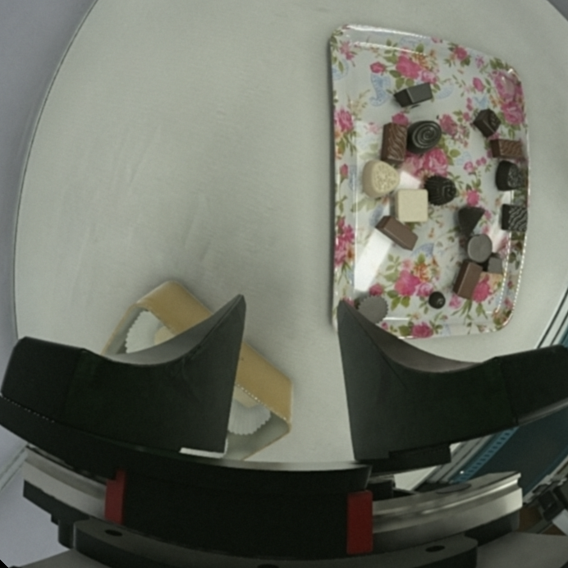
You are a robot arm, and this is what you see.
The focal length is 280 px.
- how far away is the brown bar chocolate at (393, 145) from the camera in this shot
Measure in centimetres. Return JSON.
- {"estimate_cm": 19.4}
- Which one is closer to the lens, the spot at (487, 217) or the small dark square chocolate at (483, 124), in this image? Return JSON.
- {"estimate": "small dark square chocolate at (483, 124)"}
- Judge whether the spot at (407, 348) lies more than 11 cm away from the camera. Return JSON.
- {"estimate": false}
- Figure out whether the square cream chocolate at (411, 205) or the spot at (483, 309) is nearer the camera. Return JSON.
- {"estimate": "square cream chocolate at (411, 205)"}
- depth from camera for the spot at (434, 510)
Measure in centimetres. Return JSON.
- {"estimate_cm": 2.4}
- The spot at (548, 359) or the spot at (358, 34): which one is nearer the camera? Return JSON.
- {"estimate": "spot at (548, 359)"}
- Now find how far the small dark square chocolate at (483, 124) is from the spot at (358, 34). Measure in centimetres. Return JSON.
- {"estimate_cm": 14.0}
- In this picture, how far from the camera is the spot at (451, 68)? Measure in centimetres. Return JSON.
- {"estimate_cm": 17.5}
